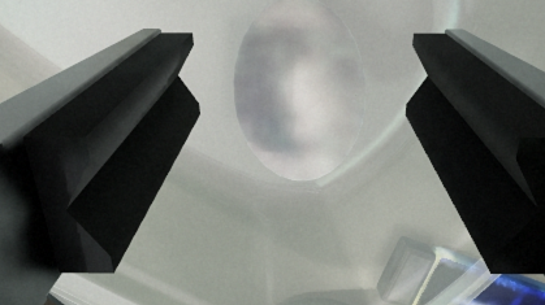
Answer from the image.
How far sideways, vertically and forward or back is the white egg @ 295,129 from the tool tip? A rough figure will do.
Left 0 cm / down 2 cm / forward 1 cm.
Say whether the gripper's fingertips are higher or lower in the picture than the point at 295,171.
Higher.
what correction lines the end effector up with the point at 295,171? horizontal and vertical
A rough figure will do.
Left 0 cm / down 4 cm.
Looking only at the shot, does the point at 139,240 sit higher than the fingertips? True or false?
False.
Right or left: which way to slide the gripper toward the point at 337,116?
Right.
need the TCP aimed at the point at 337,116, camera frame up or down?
Down.
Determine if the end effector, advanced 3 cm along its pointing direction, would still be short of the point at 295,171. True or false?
False.
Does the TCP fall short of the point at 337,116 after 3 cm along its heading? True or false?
False.
